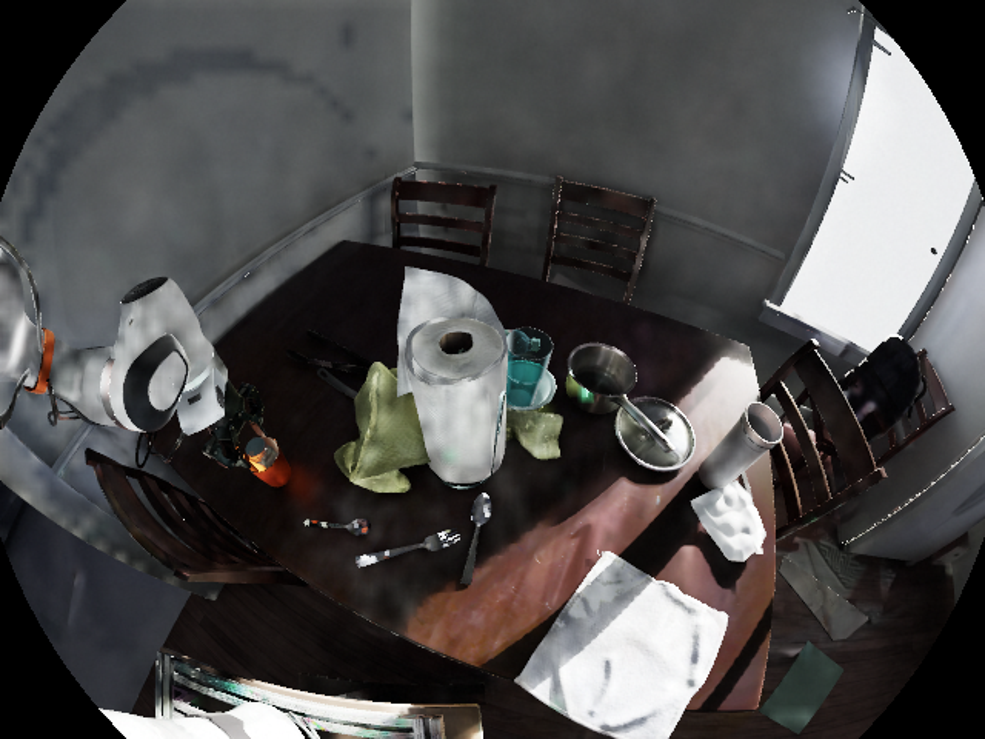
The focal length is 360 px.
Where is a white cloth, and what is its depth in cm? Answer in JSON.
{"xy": [747, 530], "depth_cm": 53.2}
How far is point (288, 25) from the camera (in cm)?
57.8
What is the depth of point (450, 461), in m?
0.55
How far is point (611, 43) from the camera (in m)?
0.87
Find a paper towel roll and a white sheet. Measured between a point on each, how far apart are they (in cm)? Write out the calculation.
Paper towel roll: at (459, 405), depth ≈ 44.0 cm
White sheet: at (622, 628), depth ≈ 44.0 cm
Offset in the image plane ≈ 44.4 cm
Depth offset = 44.0 − 44.0 = 0.0 cm
Straight-line distance = √(offset in the image plane² + depth offset²) = √(44.4² + 0.0²) = 44.4 cm
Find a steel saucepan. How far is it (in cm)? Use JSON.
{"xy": [601, 365], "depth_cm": 80.8}
